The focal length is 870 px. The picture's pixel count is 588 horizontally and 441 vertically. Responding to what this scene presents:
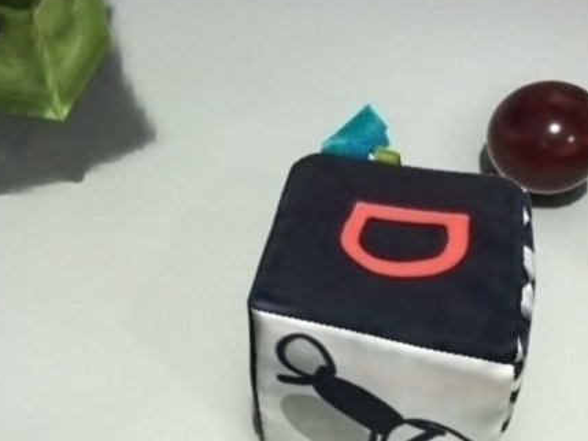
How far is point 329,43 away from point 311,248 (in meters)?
0.234

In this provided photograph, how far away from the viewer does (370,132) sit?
1.037 feet

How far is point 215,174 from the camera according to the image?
1.334 ft

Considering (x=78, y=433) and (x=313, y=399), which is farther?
(x=78, y=433)

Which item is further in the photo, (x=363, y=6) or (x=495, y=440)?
(x=363, y=6)

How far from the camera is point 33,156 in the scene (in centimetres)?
41.6

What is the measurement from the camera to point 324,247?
266 millimetres

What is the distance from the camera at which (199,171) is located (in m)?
0.408

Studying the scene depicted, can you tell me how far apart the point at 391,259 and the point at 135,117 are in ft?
0.695

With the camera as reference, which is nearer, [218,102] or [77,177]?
[77,177]

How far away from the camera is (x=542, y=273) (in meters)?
0.364

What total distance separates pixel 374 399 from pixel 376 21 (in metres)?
0.280

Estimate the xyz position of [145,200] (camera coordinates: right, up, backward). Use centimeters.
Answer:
(-6.6, 0.9, -39.6)

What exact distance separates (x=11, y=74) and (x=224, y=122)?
0.111m

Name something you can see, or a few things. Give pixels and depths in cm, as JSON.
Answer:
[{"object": "dark red plum", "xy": [547, 121], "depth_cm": 36.5}]

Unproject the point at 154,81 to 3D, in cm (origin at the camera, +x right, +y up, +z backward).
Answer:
(-7.1, 7.1, -45.3)

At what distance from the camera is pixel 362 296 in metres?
0.253

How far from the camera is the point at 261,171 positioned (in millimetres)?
407
